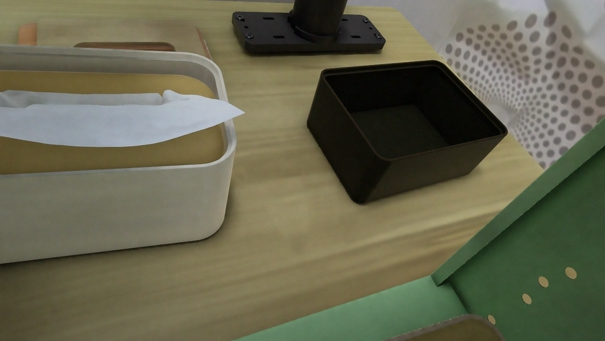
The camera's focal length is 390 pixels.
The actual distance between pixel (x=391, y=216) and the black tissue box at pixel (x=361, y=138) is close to 8.4 centimetres.
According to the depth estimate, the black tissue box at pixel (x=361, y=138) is 31.8 centimetres from the camera.
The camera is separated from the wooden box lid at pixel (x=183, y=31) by 43.4 centimetres.
